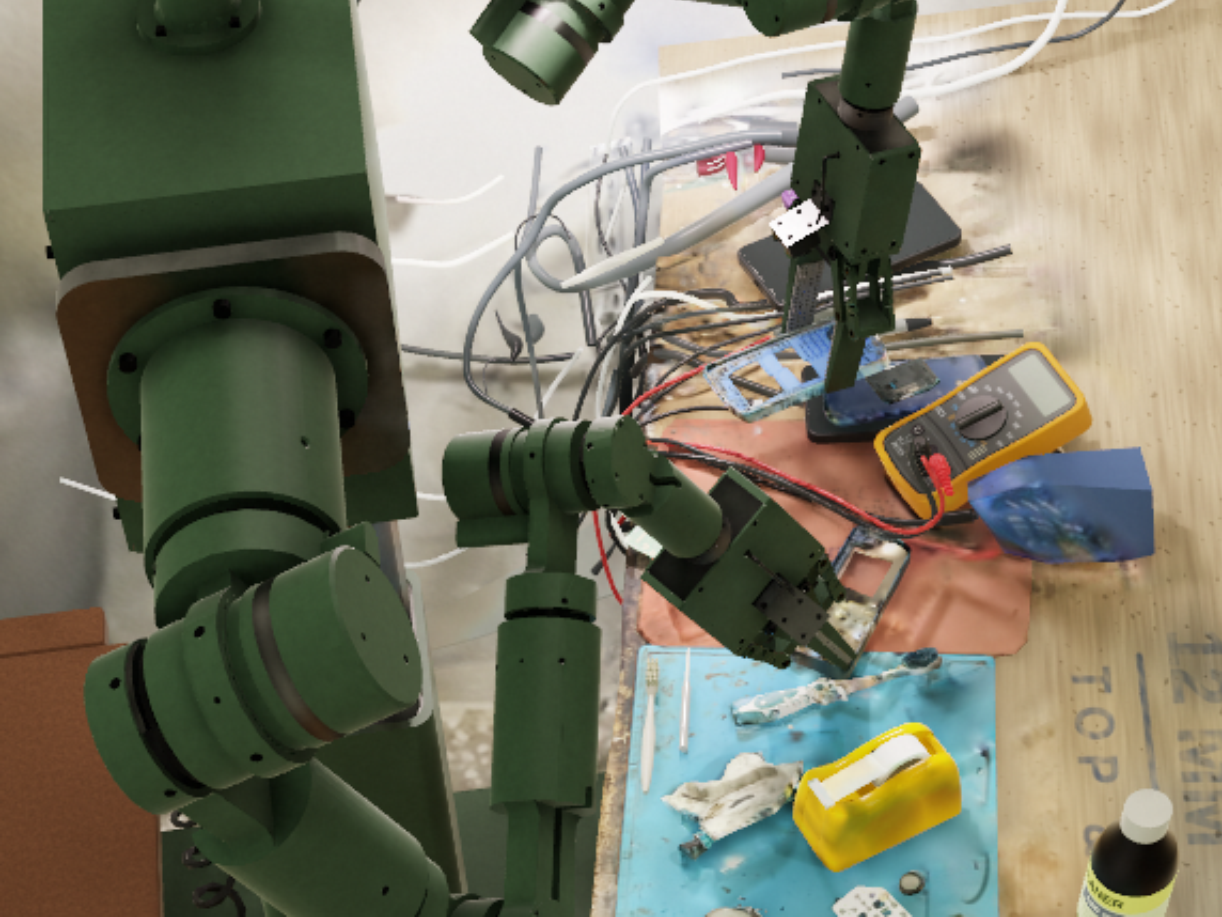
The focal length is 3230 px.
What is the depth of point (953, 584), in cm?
228.9
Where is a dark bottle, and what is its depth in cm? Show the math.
Position in the image: (1122, 851)
Edges: (1093, 847), (1176, 868)
Apparent size = √((1176 − 1093)² + (868 − 847)²) = 86 px
Actual size ≈ 5.2 cm
Distance from the camera = focal length × actual size ÷ apparent size = 3230 × 5.2 ÷ 86 = 195.3 cm
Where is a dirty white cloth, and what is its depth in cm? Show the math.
Position in the image: (718, 802)
Edges: (688, 820), (798, 761)
Apparent size = √((798 − 688)² + (820 − 761)²) = 125 px
Actual size ≈ 8.7 cm
Distance from the camera = focal length × actual size ÷ apparent size = 3230 × 8.7 ÷ 125 = 224.8 cm
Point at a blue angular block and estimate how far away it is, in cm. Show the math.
Position in the image: (1107, 524)
Edges: (978, 515), (1153, 502)
Apparent size = √((1153 − 978)² + (515 − 502)²) = 175 px
Actual size ≈ 12.3 cm
Distance from the camera = focal length × actual size ÷ apparent size = 3230 × 12.3 ÷ 175 = 227.0 cm
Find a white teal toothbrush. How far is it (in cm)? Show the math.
Position in the image: (915, 661)
Edges: (732, 716), (941, 659)
Apparent size = √((941 − 732)² + (716 − 659)²) = 217 px
Actual size ≈ 15.3 cm
Distance from the camera = focal length × actual size ÷ apparent size = 3230 × 15.3 ÷ 217 = 227.7 cm
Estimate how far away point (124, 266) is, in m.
1.73
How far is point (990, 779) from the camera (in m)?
2.17
